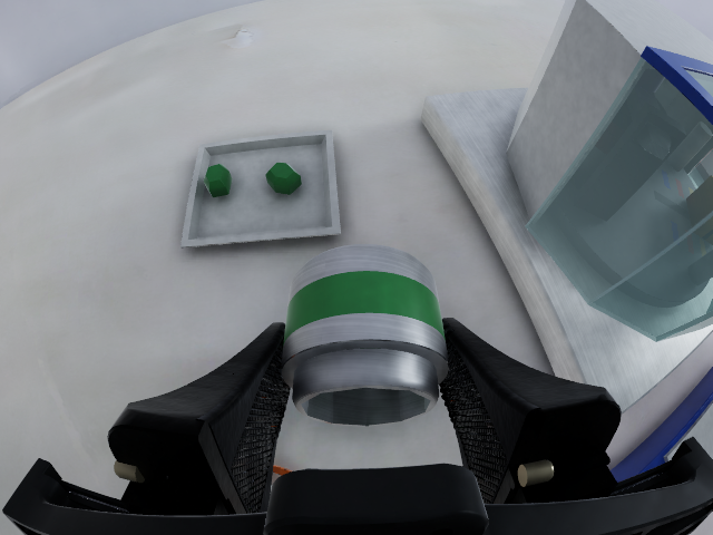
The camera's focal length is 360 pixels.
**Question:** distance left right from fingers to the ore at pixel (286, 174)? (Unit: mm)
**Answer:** 39 mm left, approximately.

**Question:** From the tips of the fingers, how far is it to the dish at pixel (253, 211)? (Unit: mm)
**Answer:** Distance is 102 mm.

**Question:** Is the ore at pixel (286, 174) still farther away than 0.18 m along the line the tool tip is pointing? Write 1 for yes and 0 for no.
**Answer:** 0

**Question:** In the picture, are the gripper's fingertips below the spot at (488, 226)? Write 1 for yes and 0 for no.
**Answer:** 1.

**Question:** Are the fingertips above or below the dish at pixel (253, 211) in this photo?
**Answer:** In the photo, the fingertips are below the dish at pixel (253, 211).

